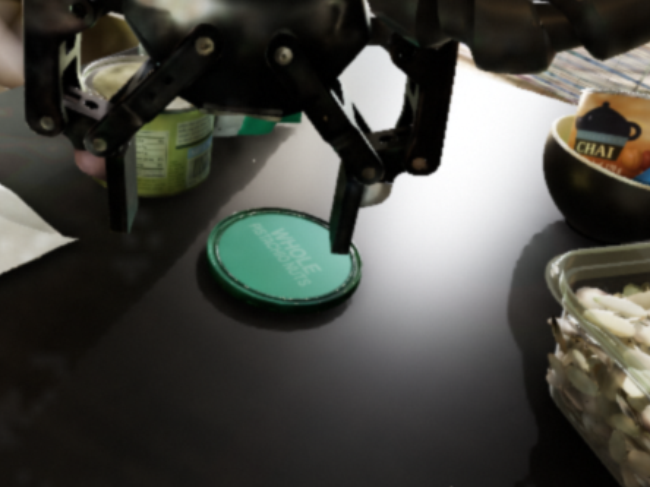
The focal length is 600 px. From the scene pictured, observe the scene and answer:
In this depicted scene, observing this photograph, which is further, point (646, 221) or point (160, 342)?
point (646, 221)

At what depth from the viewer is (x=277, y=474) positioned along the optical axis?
0.242 meters

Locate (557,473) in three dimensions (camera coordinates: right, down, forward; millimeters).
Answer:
(101, 100, 271)

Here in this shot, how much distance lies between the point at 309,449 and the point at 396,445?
39mm

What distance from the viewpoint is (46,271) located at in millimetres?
307

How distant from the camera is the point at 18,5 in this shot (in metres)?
1.637

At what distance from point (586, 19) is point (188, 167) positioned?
33.5 cm

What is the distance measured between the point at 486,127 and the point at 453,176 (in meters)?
0.124

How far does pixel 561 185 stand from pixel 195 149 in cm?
24.6

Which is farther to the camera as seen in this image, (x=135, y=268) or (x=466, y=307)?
(x=466, y=307)

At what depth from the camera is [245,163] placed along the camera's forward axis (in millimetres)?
436

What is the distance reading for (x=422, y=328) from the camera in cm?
32.9

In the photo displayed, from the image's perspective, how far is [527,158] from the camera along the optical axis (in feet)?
1.765

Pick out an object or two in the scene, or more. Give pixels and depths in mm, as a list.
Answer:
- clear plastic box (611, 370): 256 mm
- green round lid (302, 265): 342 mm
- bowl (617, 199): 383 mm

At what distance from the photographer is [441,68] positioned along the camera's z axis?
201 mm

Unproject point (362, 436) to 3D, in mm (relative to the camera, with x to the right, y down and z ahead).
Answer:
(16, 84, 265)

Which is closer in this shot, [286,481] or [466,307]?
[286,481]

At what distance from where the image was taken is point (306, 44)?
19.6 cm
